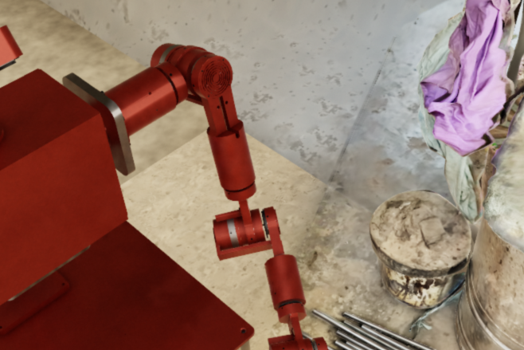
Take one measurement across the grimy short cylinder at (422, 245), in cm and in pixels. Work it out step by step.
Actual size ≈ 27.8 cm
Edge pixels: (407, 190), (439, 303)
Apparent size = √((439 - 407)² + (303 - 190)²) = 117 px
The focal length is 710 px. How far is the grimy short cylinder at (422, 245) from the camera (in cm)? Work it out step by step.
Depth = focal length · actual size / apparent size = 710 · 27.8 / 117 = 168.7 cm
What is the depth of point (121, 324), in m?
1.422
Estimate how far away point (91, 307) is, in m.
1.455
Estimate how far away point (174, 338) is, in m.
1.390
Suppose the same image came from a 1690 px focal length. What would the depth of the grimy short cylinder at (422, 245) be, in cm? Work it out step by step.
Depth = focal length · actual size / apparent size = 1690 · 27.8 / 117 = 401.6 cm
